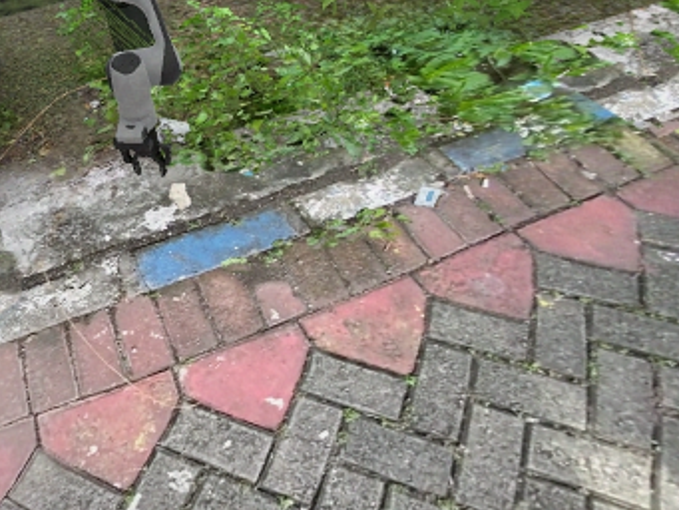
- Which object lies further away from the lens, the spot at (22,4) or the green weeds @ (218,100)?
[1] the green weeds @ (218,100) [2] the spot at (22,4)
- [2] the spot at (22,4)
- Depth check: is the spot at (130,102) in front of the spot at (425,204) from the camera's point of view?
[1] Yes [2] No
- [1] Yes
- Camera distance of the spot at (72,10)?
[1] 3.4 feet [2] 5.4 feet
- [2] 5.4 feet
- I want to know how far the spot at (128,126) is from the green weeds @ (218,100).
[1] 0.6 feet [2] 0.2 feet [3] 1.2 feet [4] 0.3 feet
- [3] 1.2 feet
- Camera distance of the spot at (279,6)?
[1] 6.0 feet [2] 13.2 feet [3] 2.8 feet
- [1] 6.0 feet
- what is distance between the spot at (22,4) and the spot at (130,102)
[1] 4.1 feet [2] 2.2 feet
- [1] 4.1 feet
- how far away is the spot at (128,54) from the camera in this shot
[1] 6.8 feet [2] 16.2 feet [3] 4.4 feet [4] 10.5 feet
- [3] 4.4 feet
